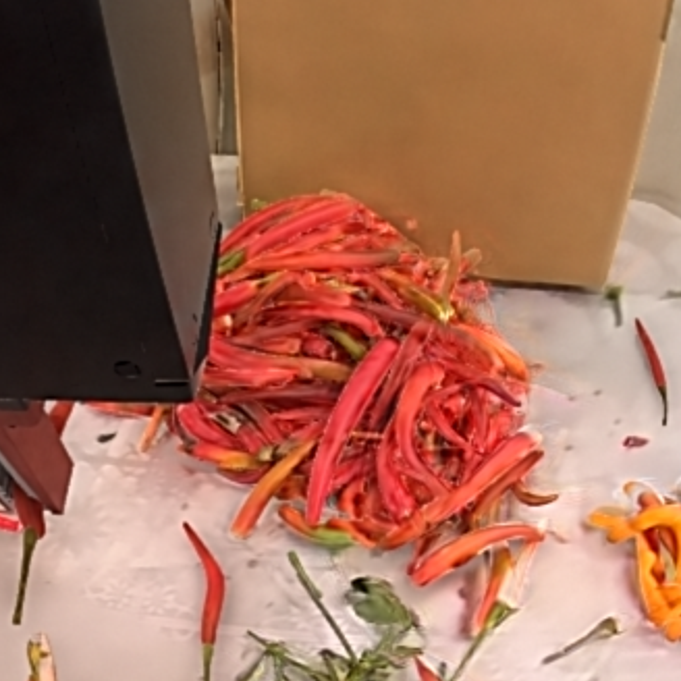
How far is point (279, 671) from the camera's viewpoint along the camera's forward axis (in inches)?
8.81

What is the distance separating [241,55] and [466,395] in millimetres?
232

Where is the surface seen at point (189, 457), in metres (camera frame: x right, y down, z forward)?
(-0.077, 0.060, 0.310)

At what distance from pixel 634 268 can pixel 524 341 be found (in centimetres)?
14.7

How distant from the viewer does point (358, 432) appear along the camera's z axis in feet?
0.984

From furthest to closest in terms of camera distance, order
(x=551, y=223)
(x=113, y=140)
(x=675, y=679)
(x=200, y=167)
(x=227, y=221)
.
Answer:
(x=227, y=221) → (x=551, y=223) → (x=675, y=679) → (x=200, y=167) → (x=113, y=140)

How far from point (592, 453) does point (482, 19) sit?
246 mm

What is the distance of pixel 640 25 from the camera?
0.299m

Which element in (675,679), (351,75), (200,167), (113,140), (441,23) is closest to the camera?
(113,140)

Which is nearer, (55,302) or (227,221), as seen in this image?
(55,302)

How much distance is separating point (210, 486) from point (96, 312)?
0.226 metres

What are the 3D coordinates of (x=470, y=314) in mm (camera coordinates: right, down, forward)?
(79, -16, 374)

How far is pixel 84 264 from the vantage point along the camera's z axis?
0.078m

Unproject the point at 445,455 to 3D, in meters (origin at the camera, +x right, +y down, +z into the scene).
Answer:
(0.051, 0.055, 0.295)

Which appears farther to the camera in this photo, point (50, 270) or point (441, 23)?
point (441, 23)

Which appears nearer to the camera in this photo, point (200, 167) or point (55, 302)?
point (55, 302)

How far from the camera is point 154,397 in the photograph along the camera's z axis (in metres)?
0.102

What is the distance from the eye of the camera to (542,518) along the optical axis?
285mm

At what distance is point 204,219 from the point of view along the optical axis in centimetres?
11.0

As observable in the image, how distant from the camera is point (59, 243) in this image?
75mm

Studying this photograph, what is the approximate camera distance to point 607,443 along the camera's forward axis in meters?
0.321

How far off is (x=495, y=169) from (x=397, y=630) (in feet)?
0.891

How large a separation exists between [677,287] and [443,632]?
0.337 meters
